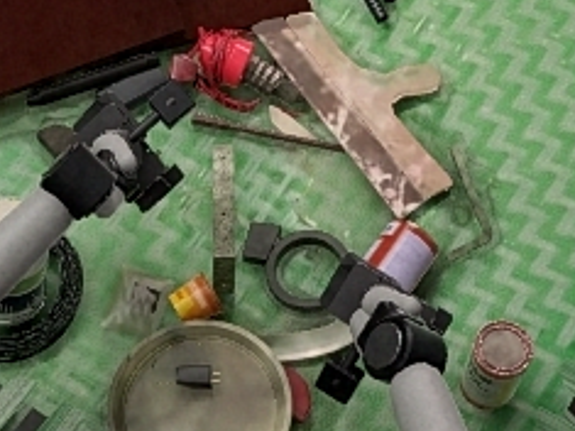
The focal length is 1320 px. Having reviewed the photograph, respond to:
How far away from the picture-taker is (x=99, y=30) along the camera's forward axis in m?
1.75

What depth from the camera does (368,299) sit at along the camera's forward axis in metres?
1.35

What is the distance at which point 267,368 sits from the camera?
1593 mm

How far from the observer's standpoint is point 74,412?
157.6 centimetres

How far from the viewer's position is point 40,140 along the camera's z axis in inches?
67.18

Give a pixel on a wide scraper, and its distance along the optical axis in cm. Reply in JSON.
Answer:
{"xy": [324, 77], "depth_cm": 177.7}

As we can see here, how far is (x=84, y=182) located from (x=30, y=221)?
2.72 inches

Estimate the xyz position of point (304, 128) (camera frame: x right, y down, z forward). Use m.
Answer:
(0.023, -0.116, 1.769)

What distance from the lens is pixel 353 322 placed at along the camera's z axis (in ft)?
4.44

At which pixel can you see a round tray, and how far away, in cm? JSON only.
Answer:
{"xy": [145, 419], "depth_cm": 157.3}

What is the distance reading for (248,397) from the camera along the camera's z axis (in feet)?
5.19

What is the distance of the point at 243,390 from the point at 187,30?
508 millimetres

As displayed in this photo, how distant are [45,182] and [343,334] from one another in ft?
1.51

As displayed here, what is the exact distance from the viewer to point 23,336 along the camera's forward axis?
1588 mm

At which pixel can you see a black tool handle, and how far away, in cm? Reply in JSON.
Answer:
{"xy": [47, 99], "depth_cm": 172.6}

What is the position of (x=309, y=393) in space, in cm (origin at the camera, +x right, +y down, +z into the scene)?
(2.7, 21.5, 158.7)
